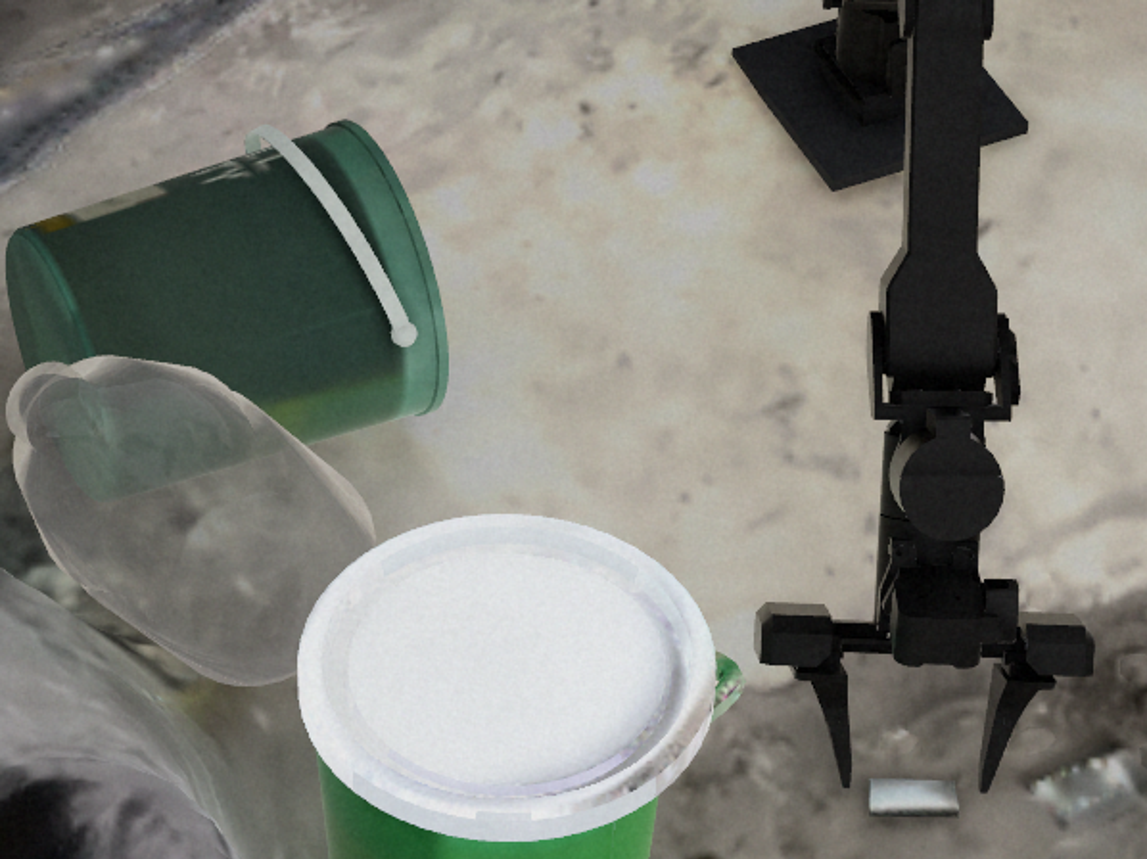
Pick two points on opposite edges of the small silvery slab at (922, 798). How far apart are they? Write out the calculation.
Real size ~ 5.0 cm
Endpoints: (868, 797), (956, 799)
Size in the image = sqrt((956 - 868)**2 + (799 - 797)**2) = 88 px
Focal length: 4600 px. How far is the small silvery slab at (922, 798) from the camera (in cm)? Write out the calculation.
Distance = focal length * real size / size in the image = 4600 * 5.0 / 88 = 261.4 cm
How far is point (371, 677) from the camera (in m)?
2.370
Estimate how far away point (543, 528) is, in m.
2.440
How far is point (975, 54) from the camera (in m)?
2.506
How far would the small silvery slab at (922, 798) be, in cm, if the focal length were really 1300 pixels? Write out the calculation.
Distance = focal length * real size / size in the image = 1300 * 5.0 / 88 = 73.9 cm
